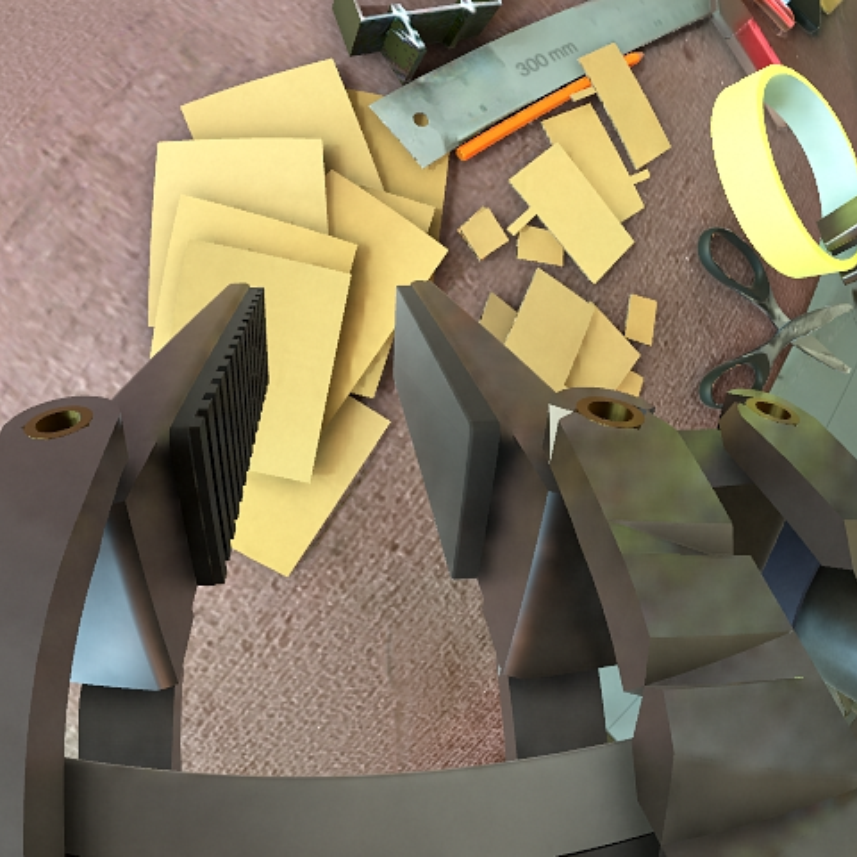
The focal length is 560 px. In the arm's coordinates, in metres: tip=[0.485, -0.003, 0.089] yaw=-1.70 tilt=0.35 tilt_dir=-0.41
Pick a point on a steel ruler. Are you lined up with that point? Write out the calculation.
Steel ruler: at (497, 91)
Spot straight below the gripper: (300, 344)
Error right in the picture ~ 0.095 m
Error up in the picture ~ 0.127 m
Picture right, in the arm's axes = (cos(yaw), sin(yaw)) = (cos(-1.70), sin(-1.70)) = (-0.129, -0.992)
Picture up, in the arm's axes = (-sin(yaw), cos(yaw)) = (0.992, -0.129)
Move = error right * picture right + error up * picture up = 0.095 * (-0.129, -0.992) + 0.127 * (0.992, -0.129) = (0.114, -0.111) m
Goal = tip + move = (0.485, -0.003) + (0.114, -0.111) = (0.599, -0.114) m
Length of the move = sqrt(0.114**2 + (-0.111)**2) = 0.159 m
Lined up (within 0.02 m)? 0.159 >= 0.02, so no
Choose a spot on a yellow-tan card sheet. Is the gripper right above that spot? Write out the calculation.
Yellow-tan card sheet: at (397, 174)
Spot straight below the gripper: (300, 344)
Error right in the picture ~ 0.044 m
Error up in the picture ~ 0.078 m
Picture right, in the arm's axes = (cos(yaw), sin(yaw)) = (cos(-1.70), sin(-1.70)) = (-0.129, -0.992)
Picture up, in the arm's axes = (-sin(yaw), cos(yaw)) = (0.992, -0.129)
Move = error right * picture right + error up * picture up = 0.044 * (-0.129, -0.992) + 0.078 * (0.992, -0.129) = (0.072, -0.054) m
Goal = tip + move = (0.485, -0.003) + (0.072, -0.054) = (0.557, -0.057) m
Length of the move = sqrt(0.072**2 + (-0.054)**2) = 0.090 m
Lined up (within 0.02 m)? 0.090 >= 0.02, so no
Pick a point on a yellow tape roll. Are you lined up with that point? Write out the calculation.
Yellow tape roll: at (750, 191)
Spot straight below the gripper: (300, 344)
Error right in the picture ~ 0.148 m
Error up in the picture ~ 0.057 m
Picture right, in the arm's axes = (cos(yaw), sin(yaw)) = (cos(-1.70), sin(-1.70)) = (-0.129, -0.992)
Picture up, in the arm's axes = (-sin(yaw), cos(yaw)) = (0.992, -0.129)
Move = error right * picture right + error up * picture up = 0.148 * (-0.129, -0.992) + 0.057 * (0.992, -0.129) = (0.037, -0.154) m
Goal = tip + move = (0.485, -0.003) + (0.037, -0.154) = (0.522, -0.157) m
Length of the move = sqrt(0.037**2 + (-0.154)**2) = 0.158 m
Lined up (within 0.02 m)? 0.158 >= 0.02, so no
